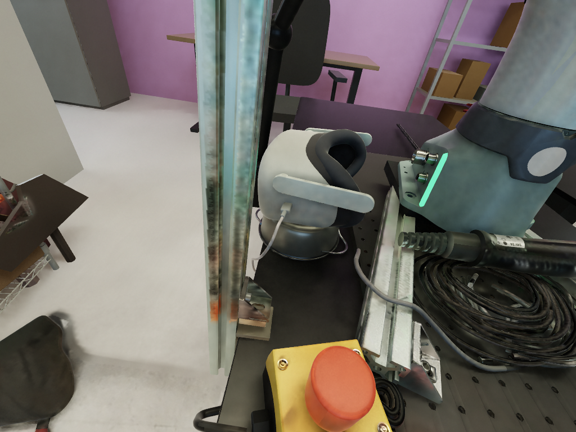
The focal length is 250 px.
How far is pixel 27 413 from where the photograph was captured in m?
0.672

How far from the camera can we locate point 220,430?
0.181 meters

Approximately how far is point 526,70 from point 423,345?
279 mm

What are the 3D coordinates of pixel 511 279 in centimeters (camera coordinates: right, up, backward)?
(28.5, -8.1, -32.1)

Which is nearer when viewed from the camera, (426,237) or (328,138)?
(426,237)

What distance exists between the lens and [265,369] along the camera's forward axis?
0.217 m

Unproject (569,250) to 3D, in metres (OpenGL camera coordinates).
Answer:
(0.314, -0.038, -0.280)

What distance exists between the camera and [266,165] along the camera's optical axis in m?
0.279

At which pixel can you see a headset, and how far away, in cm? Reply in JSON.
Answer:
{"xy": [301, 164], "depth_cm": 27.4}

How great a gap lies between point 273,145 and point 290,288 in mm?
175

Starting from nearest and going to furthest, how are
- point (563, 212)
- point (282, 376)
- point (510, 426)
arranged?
point (282, 376) < point (510, 426) < point (563, 212)

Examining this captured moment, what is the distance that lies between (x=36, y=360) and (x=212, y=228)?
39.88 inches

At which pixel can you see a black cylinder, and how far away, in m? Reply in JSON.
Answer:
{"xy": [536, 255], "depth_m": 0.279}

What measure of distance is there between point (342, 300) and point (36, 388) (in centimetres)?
95.8

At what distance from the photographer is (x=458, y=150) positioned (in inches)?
11.99

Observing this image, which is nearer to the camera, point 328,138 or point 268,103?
point 328,138

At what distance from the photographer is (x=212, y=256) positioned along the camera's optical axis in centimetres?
19.3

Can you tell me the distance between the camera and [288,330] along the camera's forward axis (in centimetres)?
26.3

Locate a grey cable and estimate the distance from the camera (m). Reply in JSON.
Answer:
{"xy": [384, 296], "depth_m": 0.238}

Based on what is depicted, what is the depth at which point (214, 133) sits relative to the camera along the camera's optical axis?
0.136 m
